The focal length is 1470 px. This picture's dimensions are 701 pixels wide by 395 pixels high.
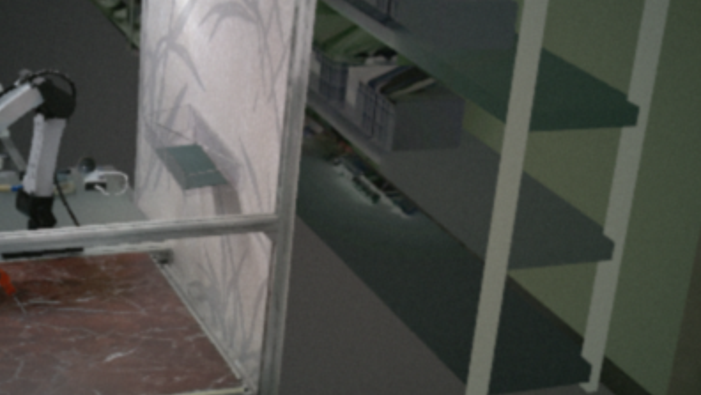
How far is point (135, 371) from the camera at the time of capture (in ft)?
10.180

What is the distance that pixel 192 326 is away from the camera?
10.885ft

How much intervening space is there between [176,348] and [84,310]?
26.2cm

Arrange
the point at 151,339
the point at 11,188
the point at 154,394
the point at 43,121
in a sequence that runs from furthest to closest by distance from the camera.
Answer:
the point at 11,188 > the point at 43,121 > the point at 151,339 > the point at 154,394

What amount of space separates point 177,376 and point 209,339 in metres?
0.188

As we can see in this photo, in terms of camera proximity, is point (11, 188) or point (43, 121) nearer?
point (43, 121)

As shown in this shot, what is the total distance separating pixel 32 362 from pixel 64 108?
0.663m

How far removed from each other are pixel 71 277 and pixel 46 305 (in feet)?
0.537

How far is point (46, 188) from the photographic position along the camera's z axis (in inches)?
138.76

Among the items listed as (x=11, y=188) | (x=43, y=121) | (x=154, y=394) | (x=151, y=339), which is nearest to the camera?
(x=154, y=394)

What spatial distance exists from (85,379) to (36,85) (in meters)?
0.744

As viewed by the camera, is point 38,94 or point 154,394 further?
point 38,94

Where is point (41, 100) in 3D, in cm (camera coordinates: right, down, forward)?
(-71.5, -22.5, 342.9)

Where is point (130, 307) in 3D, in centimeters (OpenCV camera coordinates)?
(-50.4, 25.1, 337.8)

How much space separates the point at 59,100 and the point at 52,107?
0.024m

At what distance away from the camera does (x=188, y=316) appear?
132.49 inches

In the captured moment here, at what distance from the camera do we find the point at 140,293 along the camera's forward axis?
345.2cm

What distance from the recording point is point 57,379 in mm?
3035

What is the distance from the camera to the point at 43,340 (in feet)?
10.450

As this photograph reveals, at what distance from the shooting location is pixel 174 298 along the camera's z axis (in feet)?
11.297

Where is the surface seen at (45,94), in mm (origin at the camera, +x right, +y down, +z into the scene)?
(-704, -236, 3412)

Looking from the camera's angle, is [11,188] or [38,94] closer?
[38,94]

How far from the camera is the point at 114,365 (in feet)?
10.220
